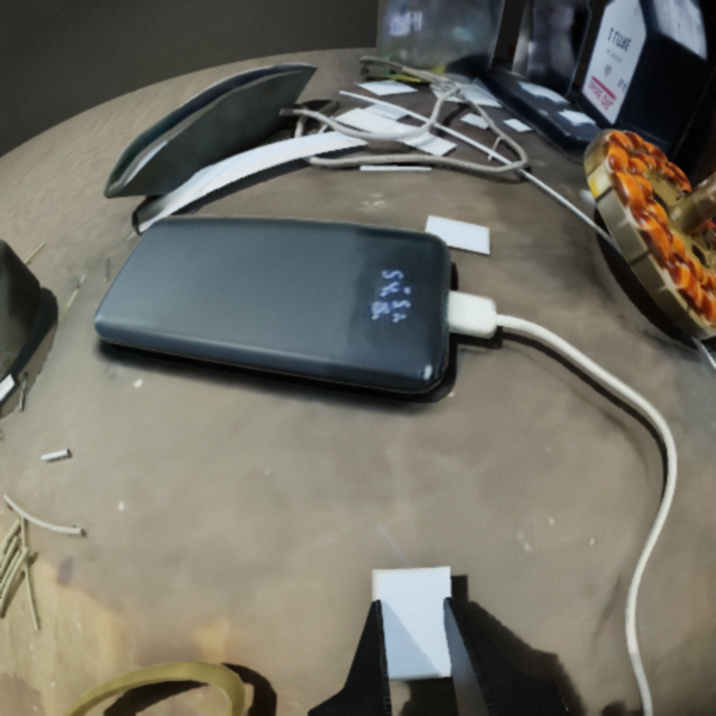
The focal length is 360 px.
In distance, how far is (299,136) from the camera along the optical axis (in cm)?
19.6

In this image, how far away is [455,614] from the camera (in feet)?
0.203

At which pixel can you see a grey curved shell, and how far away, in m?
[157,150], 0.135 m

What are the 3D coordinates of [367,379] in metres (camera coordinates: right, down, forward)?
(0.003, 0.007, 0.111)

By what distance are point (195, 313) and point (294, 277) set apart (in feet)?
0.127

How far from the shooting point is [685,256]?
114mm

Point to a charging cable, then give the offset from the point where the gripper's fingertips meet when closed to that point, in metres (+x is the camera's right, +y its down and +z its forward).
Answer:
[485,320], offset (0.032, -0.072, 0.046)

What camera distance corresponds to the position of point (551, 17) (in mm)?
192

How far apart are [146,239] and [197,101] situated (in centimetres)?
8.7

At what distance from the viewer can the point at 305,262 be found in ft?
0.426

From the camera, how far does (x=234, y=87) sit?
15.5cm

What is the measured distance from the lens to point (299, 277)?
126 millimetres

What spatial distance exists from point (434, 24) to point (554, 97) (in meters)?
0.124

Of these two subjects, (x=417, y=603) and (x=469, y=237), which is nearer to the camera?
(x=417, y=603)

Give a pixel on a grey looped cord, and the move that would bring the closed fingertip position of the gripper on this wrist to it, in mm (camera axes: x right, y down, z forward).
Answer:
(414, 157), offset (19, -172, 106)

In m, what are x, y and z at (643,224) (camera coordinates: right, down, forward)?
(0.121, -0.057, 0.111)

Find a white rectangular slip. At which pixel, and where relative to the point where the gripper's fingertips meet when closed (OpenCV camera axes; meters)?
[478, 235], offset (0.043, -0.116, 0.080)

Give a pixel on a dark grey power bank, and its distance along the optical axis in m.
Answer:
[304, 318], 0.118 m

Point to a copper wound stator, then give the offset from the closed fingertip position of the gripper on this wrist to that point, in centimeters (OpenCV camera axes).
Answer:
[616,165], offset (10.8, -14.9, 4.8)

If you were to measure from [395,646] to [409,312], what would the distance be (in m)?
0.100

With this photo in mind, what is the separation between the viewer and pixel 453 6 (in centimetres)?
18.5

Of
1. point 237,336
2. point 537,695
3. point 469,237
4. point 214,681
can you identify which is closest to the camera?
point 537,695

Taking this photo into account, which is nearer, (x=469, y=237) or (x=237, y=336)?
(x=237, y=336)
